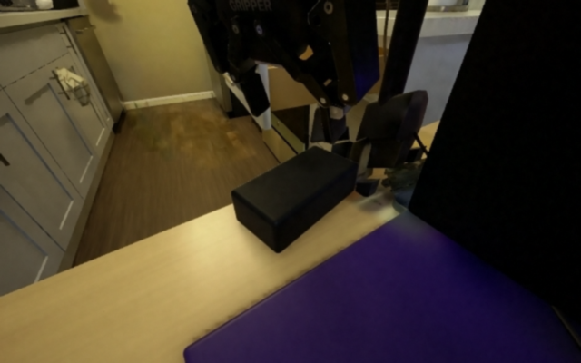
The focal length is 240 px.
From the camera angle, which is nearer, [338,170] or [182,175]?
[338,170]

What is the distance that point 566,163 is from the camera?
0.476 ft

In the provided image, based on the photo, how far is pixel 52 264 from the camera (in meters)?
0.905

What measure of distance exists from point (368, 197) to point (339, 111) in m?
0.179

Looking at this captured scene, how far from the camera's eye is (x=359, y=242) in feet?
0.747

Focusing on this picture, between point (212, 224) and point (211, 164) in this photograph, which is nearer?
point (212, 224)

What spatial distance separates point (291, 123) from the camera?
130.9cm

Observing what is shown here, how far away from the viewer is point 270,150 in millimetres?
1827

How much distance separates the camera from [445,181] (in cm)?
21.3

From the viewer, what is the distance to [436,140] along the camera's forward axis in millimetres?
208

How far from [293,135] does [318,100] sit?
118.2cm

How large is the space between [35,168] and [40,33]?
33.99 inches

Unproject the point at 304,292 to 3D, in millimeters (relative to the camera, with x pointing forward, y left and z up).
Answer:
(189, -11, -89)

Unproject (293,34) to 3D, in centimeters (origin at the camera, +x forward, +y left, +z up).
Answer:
(13.9, -0.2, 8.7)

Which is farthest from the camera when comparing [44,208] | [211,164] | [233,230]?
[211,164]

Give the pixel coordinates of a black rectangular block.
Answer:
[288, 189]

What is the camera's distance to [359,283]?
0.637 feet

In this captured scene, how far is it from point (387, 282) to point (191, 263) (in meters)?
0.185
